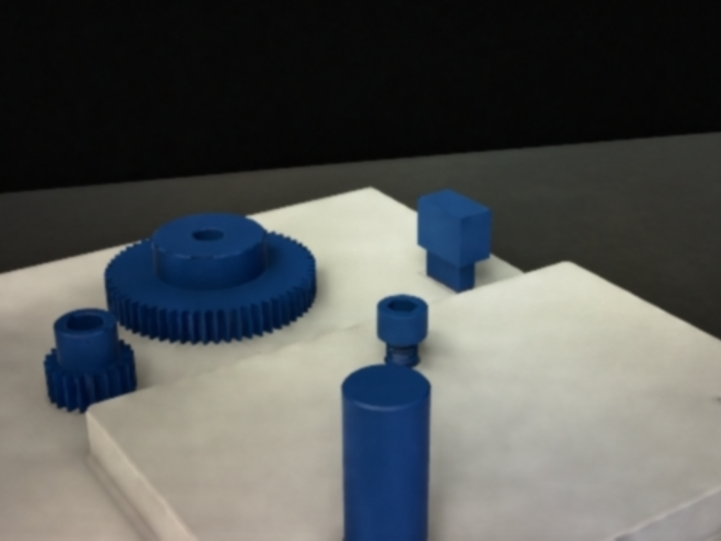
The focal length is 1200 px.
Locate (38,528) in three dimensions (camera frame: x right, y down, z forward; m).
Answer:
(-0.070, 0.056, 0.262)

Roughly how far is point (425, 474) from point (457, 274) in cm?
14.4

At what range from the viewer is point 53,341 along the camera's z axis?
33.9 cm

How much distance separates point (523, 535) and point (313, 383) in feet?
0.242

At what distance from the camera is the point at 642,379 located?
0.290 meters

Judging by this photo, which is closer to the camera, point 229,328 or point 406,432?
point 406,432

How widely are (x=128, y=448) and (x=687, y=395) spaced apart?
130 mm

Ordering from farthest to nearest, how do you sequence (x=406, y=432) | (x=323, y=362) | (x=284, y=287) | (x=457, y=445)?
(x=284, y=287), (x=323, y=362), (x=457, y=445), (x=406, y=432)

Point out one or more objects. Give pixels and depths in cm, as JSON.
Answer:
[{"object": "blue cylinder", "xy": [398, 511], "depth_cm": 22.2}, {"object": "large blue gear", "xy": [171, 283], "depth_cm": 34.7}, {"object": "small blue bolt", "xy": [404, 325], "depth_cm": 28.9}, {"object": "small blue gear", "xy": [74, 370], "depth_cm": 30.3}]

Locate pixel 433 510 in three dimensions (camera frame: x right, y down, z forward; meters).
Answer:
(0.015, 0.049, 0.244)

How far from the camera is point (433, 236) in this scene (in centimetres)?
36.4

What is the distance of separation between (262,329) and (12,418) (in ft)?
0.238

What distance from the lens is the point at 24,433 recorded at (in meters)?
0.296

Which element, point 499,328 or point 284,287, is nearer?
point 499,328

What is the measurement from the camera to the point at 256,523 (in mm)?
240

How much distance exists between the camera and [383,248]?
0.395m

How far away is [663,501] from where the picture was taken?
9.65 inches

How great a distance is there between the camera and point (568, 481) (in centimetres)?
25.2
